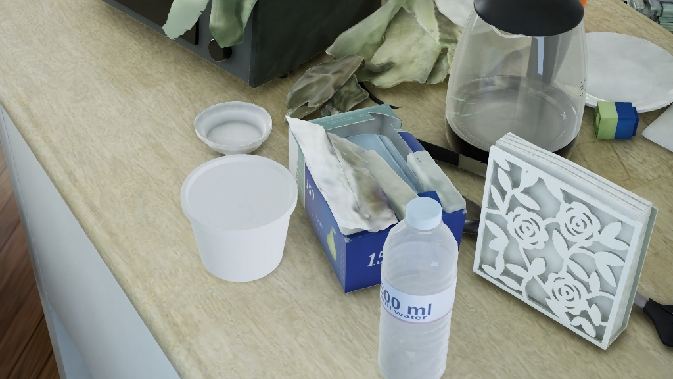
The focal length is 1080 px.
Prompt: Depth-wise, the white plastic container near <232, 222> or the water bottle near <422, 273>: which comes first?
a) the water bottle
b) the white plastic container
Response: a) the water bottle

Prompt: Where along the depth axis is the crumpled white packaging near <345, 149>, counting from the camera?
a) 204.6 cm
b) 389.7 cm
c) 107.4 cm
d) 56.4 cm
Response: c) 107.4 cm

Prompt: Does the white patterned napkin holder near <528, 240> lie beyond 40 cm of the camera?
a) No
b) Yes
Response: b) Yes

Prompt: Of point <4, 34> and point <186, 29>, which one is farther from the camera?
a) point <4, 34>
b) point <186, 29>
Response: a) point <4, 34>

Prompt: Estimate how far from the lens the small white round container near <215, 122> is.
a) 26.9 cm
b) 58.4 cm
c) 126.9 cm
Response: c) 126.9 cm

